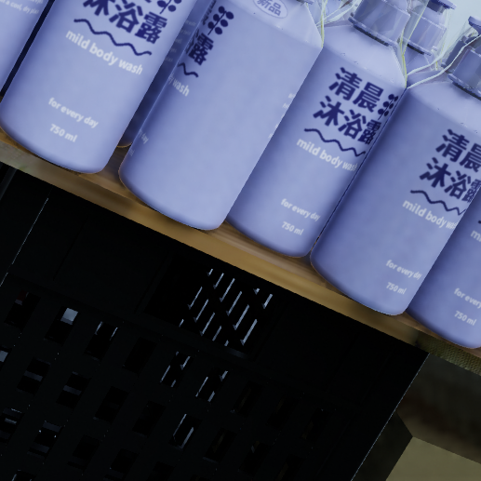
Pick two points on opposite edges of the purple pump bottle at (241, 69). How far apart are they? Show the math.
Physical span ~ 8.0 cm
Edge pixels: (189, 40), (293, 99)
Span in pixels = sqrt((293 - 189)**2 + (99 - 40)**2) = 120 px
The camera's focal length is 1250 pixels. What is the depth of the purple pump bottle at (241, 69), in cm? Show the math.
Distance from the camera = focal length * physical span / span in pixels = 1250 * 8.0 / 120 = 83.3 cm
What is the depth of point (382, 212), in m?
0.871
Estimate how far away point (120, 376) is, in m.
0.891
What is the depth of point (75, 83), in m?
0.788
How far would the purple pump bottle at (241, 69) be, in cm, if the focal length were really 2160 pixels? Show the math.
Distance from the camera = focal length * physical span / span in pixels = 2160 * 8.0 / 120 = 144.0 cm
